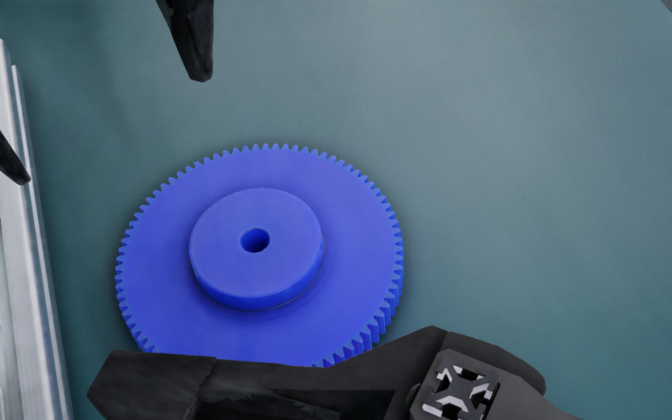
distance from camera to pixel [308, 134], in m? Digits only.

0.444

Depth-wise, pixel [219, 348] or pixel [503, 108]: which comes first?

pixel [219, 348]

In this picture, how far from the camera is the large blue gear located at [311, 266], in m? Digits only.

0.368

